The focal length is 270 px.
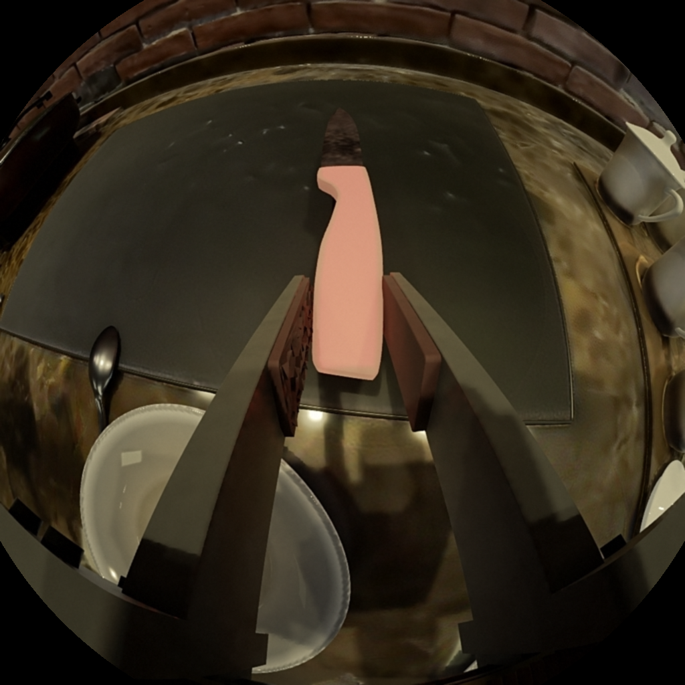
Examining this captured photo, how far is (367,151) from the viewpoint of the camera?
0.180 meters

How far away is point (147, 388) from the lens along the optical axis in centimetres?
13.2

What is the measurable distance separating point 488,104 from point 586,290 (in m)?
0.315

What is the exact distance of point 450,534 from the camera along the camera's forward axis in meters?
0.107

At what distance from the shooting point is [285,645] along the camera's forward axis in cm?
7.3

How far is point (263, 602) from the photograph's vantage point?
9.0 cm

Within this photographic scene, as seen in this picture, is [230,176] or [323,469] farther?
[230,176]

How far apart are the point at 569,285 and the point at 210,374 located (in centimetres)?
24.3

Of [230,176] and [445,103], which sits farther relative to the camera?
[445,103]

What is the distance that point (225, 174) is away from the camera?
0.176 metres

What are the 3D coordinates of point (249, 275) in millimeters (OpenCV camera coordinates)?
(-52, -38, 145)

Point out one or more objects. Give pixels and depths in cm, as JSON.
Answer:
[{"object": "white tea mug", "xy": [616, 202], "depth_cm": 16.1}, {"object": "knife", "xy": [342, 308], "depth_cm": 9.1}, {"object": "silver spoon", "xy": [108, 345], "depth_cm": 12.6}]

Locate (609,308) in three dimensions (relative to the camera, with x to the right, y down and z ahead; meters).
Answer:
(0.216, -0.027, 0.144)

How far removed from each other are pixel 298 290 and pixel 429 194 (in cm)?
14.1

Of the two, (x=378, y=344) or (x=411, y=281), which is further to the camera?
(x=411, y=281)

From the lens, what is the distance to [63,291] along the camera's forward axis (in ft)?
0.494

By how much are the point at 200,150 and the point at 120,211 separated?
9.6 cm

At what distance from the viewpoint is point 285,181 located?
6.66 inches
